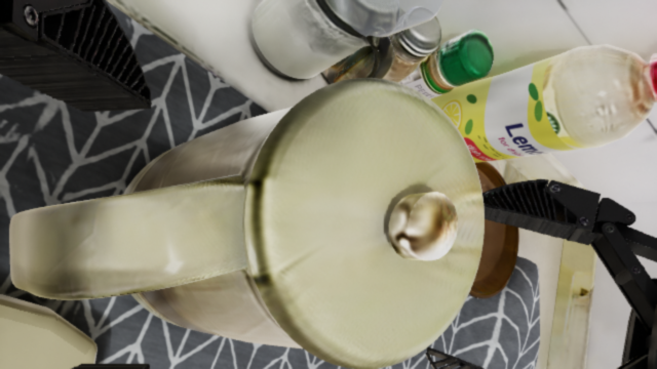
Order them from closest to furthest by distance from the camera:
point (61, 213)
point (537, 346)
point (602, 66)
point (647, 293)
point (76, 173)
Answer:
point (61, 213) < point (647, 293) < point (76, 173) < point (602, 66) < point (537, 346)

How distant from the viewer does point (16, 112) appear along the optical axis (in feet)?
0.91

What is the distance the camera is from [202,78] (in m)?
0.35

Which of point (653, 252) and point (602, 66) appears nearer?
point (653, 252)

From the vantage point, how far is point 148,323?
1.023ft

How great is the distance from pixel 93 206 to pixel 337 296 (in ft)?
0.31

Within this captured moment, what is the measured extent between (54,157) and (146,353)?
132mm

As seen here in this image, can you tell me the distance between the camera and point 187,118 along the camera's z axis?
0.34 metres

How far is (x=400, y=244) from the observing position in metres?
0.20

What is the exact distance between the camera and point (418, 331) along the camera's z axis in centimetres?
21.9

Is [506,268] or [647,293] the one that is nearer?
[647,293]

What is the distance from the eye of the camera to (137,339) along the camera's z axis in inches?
12.08

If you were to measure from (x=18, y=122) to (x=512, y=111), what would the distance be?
33.1cm

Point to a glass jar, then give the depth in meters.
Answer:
[319, 32], 0.341 meters

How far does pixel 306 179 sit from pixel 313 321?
0.176 feet

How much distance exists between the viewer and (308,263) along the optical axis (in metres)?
0.19

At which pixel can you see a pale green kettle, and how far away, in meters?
(204, 244), 0.174 meters

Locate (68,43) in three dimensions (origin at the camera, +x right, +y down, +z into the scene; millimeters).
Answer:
(-70, -38, 133)

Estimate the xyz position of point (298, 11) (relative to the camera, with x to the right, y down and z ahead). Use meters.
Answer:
(-0.021, -0.118, 0.337)
